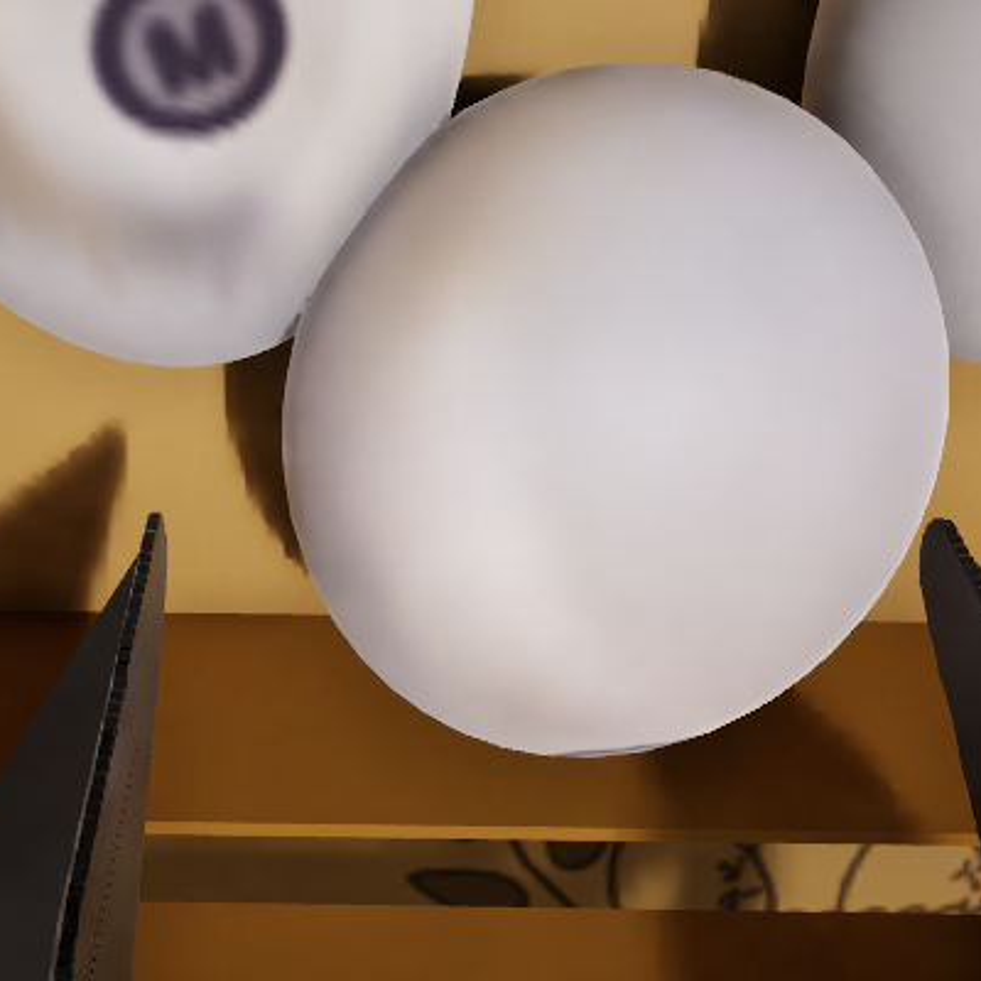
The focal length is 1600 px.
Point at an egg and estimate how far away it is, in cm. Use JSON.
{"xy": [700, 295], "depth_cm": 8.6}
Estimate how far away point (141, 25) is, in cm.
8.3
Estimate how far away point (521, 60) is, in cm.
12.8
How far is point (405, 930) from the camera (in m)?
0.114
